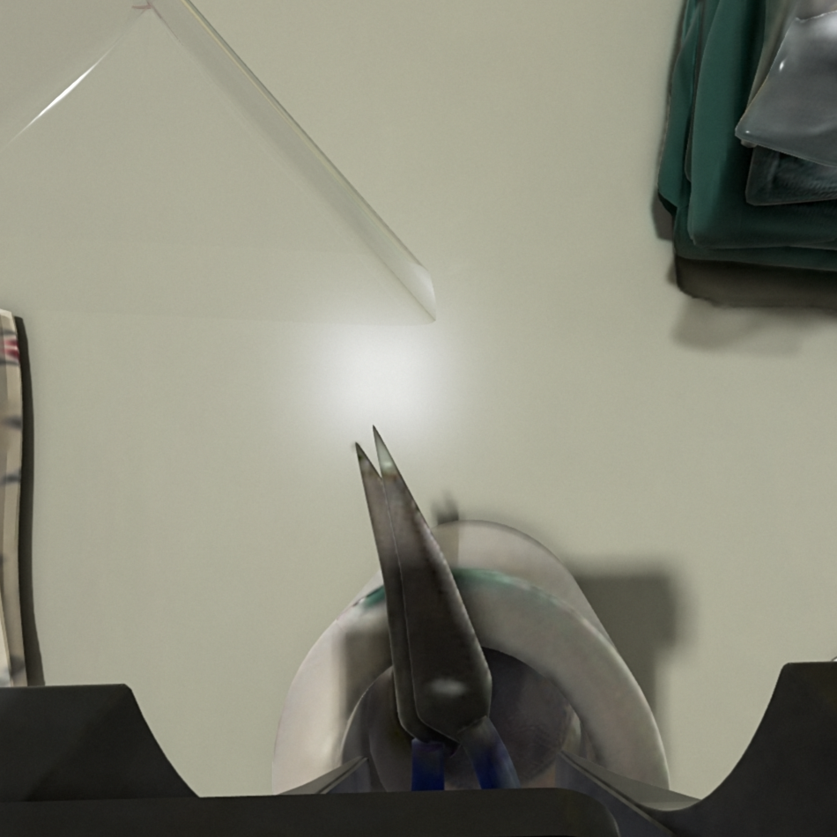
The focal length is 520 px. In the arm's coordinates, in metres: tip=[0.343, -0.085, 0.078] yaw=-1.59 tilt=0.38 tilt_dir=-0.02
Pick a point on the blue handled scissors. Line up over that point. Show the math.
Blue handled scissors: pixel (425, 610)
Where the gripper would land: (461, 717)
Gap right in the image ~ -0.008 m
Gap up in the image ~ 0.042 m
Image right, in the arm's axes = (cos(yaw), sin(yaw)) = (cos(-1.59), sin(-1.59)) = (-0.019, -1.000)
Image up, in the arm's axes = (-sin(yaw), cos(yaw)) = (1.000, -0.019)
Move = gap right * image right + gap up * image up = -0.008 * (-0.019, -1.000) + 0.042 * (1.000, -0.019) = (0.042, 0.007) m
Target = tip + move = (0.343, -0.085) + (0.042, 0.007) = (0.385, -0.078) m
Length of the move = sqrt(0.042**2 + 0.007**2) = 0.043 m
Lined up already (within 0.02 m)? 0.043 >= 0.02, so no
